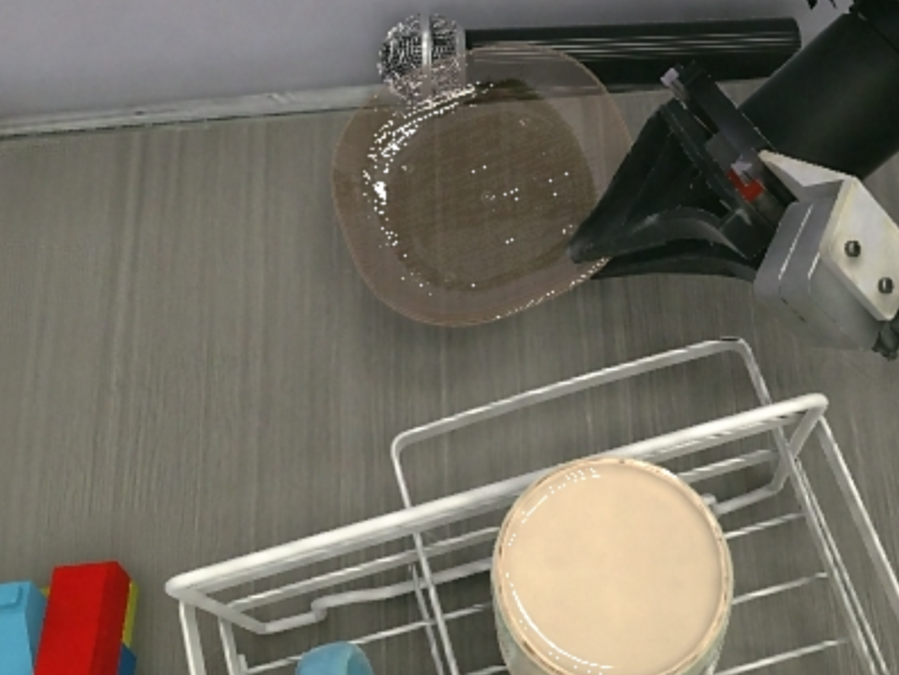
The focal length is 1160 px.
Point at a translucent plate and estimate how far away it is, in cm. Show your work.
Pixel: (418, 160)
Endpoints: (345, 240), (626, 127)
Span in the image = sqrt((626 - 345)**2 + (240 - 127)**2) = 303 px
True span ~ 14.5 cm
Distance = focal length * true span / span in the image = 1160 * 14.5 / 303 = 55.5 cm
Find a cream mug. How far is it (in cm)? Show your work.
Pixel: (595, 537)
Endpoints: (494, 615), (728, 617)
Span in the image = sqrt((728 - 494)**2 + (617 - 615)**2) = 234 px
True span ~ 7.1 cm
Distance = focal length * true span / span in the image = 1160 * 7.1 / 234 = 35.2 cm
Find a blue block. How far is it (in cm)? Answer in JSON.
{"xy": [3, 614], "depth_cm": 52.5}
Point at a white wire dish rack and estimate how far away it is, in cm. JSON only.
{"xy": [244, 564], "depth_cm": 42.5}
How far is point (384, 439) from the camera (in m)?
0.584
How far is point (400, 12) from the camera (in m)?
0.653
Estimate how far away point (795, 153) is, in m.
0.453
